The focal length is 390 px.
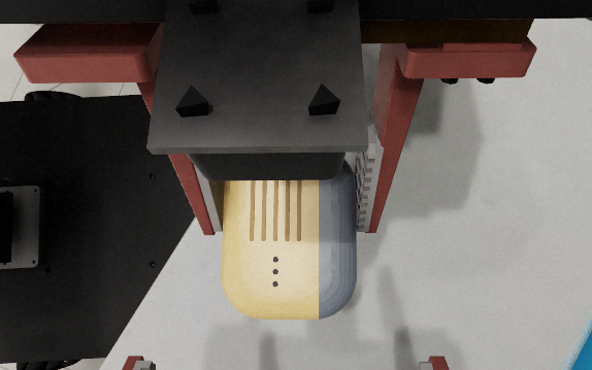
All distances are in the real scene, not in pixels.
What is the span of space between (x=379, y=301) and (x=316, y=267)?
0.14 m

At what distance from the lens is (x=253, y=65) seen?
0.167 feet

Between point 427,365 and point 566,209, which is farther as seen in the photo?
point 566,209

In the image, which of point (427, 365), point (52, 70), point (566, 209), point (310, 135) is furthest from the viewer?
point (566, 209)

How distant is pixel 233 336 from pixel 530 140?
23.3cm

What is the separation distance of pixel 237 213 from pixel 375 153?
5.3 cm

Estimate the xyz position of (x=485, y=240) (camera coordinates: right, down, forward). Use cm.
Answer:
(12.1, 3.5, 24.5)

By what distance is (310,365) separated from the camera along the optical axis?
24.9 centimetres

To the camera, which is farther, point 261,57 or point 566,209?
point 566,209

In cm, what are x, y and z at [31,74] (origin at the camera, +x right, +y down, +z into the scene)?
(-5.5, -2.3, 8.2)

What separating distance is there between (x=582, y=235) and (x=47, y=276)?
933 mm

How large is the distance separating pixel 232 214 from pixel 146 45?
2.63 inches

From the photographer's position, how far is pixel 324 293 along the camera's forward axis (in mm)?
129

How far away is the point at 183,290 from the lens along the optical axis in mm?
265

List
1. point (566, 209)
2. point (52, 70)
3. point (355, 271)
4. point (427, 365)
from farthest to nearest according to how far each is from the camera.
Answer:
point (566, 209) → point (355, 271) → point (427, 365) → point (52, 70)

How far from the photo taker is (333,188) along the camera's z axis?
13.3 cm

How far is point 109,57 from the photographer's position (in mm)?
78

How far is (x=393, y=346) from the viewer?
0.800ft

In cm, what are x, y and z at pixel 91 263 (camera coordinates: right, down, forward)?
(-43.0, 16.4, 83.6)

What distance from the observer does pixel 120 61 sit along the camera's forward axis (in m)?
0.08

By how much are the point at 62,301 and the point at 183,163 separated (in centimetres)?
88.4

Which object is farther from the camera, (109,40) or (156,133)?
(109,40)

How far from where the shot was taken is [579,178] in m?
0.24
